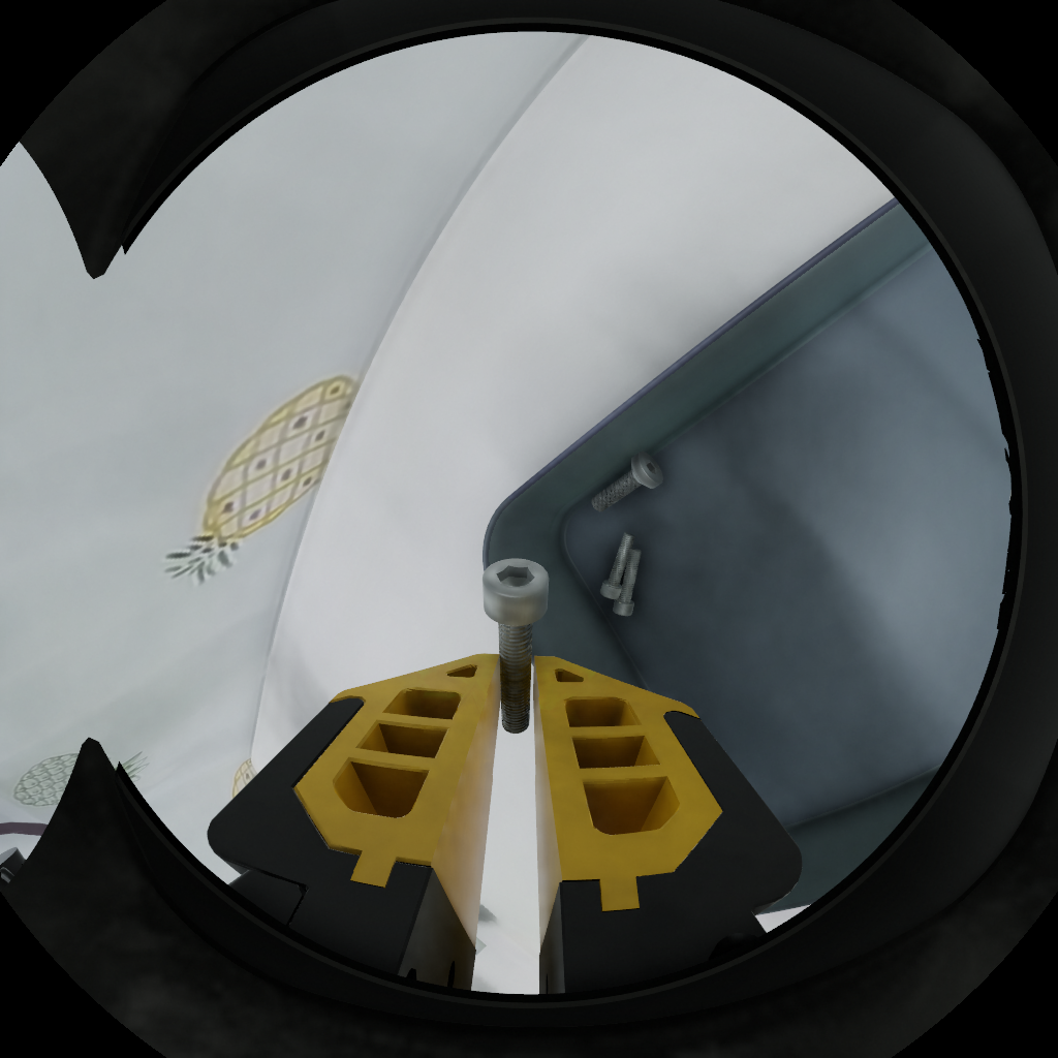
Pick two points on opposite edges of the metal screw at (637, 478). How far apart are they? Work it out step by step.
Physical size ≈ 2.2 cm
Edge pixels: (611, 505), (655, 460)
Size in pixels = sqrt((655 - 611)^2 + (505 - 460)^2) = 63 px
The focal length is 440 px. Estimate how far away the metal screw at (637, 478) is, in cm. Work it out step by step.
Depth = focal length * physical size / size in pixels = 440 * 2.2 / 63 = 15.4 cm
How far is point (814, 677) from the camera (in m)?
0.127
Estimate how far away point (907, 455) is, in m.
0.101
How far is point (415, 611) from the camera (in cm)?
23.0
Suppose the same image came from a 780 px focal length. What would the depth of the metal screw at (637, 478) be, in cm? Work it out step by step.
Depth = focal length * physical size / size in pixels = 780 * 2.2 / 63 = 27.2 cm
